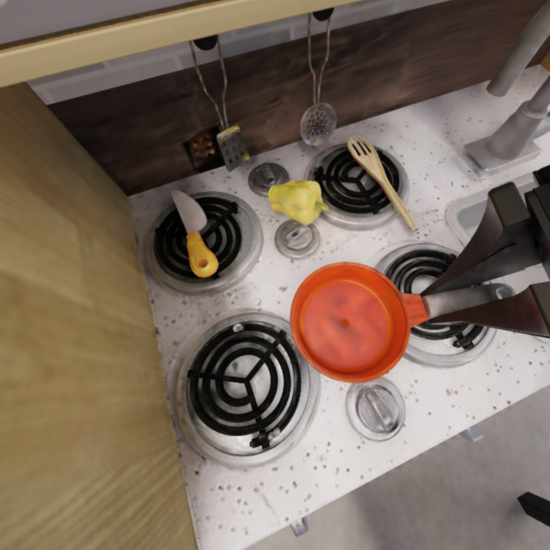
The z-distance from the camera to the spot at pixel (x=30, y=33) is 107 mm.
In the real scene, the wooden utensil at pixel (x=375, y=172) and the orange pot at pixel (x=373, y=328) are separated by 204 mm, point to point.
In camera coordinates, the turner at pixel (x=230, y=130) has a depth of 284 mm.
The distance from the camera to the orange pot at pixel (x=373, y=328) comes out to 238 mm.
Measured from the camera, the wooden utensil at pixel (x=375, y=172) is 337 mm away.
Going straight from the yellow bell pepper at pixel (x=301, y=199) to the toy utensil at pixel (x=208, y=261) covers 115 mm.
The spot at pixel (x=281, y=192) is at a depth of 319 mm.
